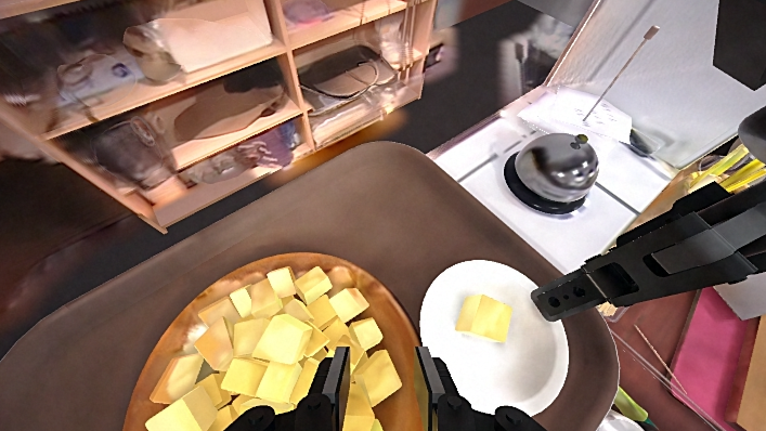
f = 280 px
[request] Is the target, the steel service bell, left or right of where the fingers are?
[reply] right
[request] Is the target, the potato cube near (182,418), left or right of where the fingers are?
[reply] left
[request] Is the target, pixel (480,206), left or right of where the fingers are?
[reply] right
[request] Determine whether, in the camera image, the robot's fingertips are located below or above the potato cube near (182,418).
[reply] above
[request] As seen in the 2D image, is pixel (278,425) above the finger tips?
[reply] no
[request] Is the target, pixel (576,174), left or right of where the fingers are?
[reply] right
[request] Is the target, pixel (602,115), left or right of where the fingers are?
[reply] right
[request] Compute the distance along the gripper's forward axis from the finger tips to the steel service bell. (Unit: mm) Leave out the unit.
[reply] 143
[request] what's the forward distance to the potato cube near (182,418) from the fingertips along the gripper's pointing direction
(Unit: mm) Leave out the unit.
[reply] 16
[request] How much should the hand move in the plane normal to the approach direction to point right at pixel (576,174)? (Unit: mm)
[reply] 192 to the right, then 109 up
